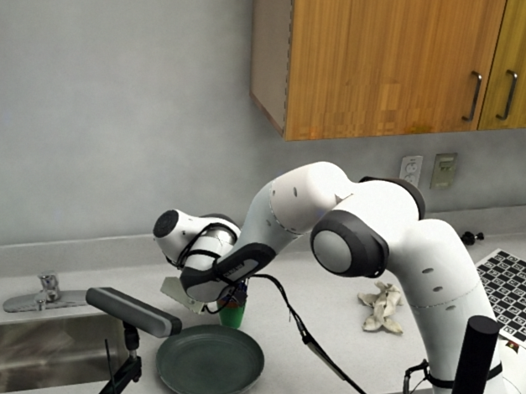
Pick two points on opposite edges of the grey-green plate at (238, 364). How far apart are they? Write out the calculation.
True size ≈ 24.9 cm
Opposite edges: (156, 362), (264, 362)
Size in pixels = 264 - 156 = 108 px
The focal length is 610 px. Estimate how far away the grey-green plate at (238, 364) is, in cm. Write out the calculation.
Distance = focal length × true size / size in pixels = 610 × 24.9 / 108 = 140.6 cm
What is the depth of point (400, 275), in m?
0.906
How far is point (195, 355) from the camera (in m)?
1.452
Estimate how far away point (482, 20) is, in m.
1.280
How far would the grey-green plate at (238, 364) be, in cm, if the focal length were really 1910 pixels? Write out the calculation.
Distance = focal length × true size / size in pixels = 1910 × 24.9 / 108 = 440.4 cm
